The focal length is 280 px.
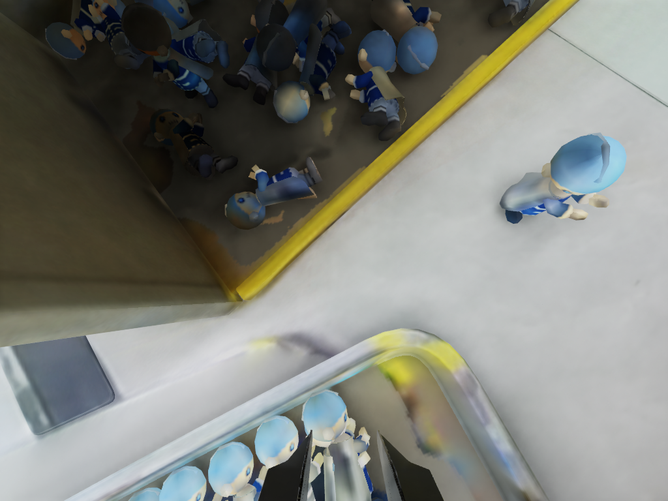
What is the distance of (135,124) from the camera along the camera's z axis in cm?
22.2

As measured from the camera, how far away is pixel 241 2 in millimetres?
220

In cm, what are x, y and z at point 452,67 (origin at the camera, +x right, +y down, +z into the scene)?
(7.6, -11.8, 18.1)

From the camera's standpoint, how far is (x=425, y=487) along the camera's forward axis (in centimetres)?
8.2

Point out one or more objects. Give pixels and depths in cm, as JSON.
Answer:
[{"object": "figurine", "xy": [329, 467], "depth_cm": 14.4}]

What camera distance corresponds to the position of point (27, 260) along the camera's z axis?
8.8 cm

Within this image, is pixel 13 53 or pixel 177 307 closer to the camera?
pixel 177 307

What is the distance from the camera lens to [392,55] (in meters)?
0.171

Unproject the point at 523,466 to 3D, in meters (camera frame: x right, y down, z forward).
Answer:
(0.089, 0.102, 0.132)

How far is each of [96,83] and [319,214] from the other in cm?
22.9

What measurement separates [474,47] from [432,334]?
18.2 cm

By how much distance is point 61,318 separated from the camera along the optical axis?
8.7 cm

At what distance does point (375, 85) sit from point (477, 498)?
237 mm

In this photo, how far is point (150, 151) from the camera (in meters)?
0.216

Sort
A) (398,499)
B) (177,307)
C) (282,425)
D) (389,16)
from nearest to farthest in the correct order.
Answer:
(398,499) < (177,307) < (282,425) < (389,16)

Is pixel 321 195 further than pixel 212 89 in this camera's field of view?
No

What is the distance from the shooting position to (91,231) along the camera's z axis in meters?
0.121

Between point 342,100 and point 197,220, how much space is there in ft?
0.428
